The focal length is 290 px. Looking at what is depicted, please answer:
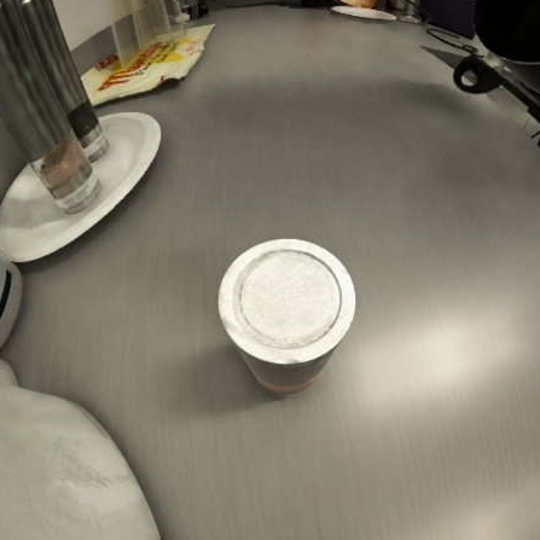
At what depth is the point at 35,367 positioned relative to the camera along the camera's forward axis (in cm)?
16.1

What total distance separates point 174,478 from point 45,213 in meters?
0.283

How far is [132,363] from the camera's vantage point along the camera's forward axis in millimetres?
164

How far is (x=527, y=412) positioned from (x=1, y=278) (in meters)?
0.412

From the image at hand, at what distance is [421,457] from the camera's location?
125mm

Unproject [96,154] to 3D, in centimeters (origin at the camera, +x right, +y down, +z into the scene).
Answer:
(-20.0, -13.2, 27.0)

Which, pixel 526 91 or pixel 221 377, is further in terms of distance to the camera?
pixel 526 91

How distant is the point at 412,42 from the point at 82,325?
878 mm

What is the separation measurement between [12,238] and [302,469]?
0.323 m

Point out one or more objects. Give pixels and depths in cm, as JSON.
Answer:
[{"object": "white plate", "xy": [122, 167], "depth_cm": 26.2}, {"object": "mill", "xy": [77, 183], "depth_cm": 21.3}]

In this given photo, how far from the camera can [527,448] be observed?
0.111m

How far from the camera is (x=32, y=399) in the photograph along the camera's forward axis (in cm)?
10.2

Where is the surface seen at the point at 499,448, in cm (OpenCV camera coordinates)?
(14.6, 11.5, 11.7)

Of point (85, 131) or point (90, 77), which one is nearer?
point (85, 131)

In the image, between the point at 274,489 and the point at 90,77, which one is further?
the point at 90,77

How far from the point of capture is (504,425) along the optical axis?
124 mm

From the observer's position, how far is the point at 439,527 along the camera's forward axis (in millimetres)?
98

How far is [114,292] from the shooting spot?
190 millimetres
